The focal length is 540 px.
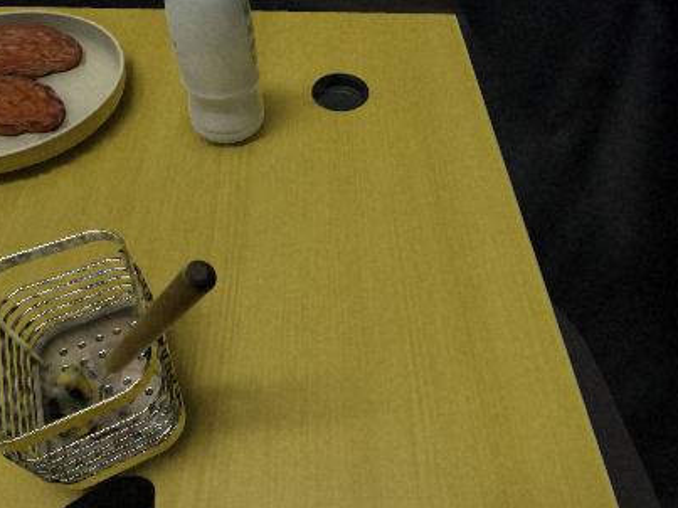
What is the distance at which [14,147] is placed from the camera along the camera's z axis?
0.490m

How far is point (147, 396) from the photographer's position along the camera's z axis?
1.209 ft

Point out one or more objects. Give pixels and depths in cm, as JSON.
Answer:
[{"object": "beige plate", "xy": [100, 81], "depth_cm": 53.7}, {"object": "wire basket", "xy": [123, 416], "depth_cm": 36.3}]

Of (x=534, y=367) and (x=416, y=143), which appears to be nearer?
(x=534, y=367)

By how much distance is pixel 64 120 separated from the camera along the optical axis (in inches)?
20.00

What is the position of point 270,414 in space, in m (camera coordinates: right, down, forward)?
(-0.038, 0.094, 0.375)

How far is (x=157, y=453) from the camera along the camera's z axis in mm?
357

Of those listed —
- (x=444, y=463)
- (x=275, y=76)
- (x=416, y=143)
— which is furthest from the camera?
(x=275, y=76)

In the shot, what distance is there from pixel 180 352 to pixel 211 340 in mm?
20

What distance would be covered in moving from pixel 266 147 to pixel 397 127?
0.128 meters

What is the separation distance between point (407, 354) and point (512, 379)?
74 mm

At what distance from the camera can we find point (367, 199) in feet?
1.527

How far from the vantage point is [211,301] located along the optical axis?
1.365 feet

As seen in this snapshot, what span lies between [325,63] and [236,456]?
1.279 ft

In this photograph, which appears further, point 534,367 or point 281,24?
point 281,24

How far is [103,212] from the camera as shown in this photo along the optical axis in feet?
1.502

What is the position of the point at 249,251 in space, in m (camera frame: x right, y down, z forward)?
(-0.063, -0.010, 0.438)

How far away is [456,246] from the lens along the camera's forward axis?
0.440m
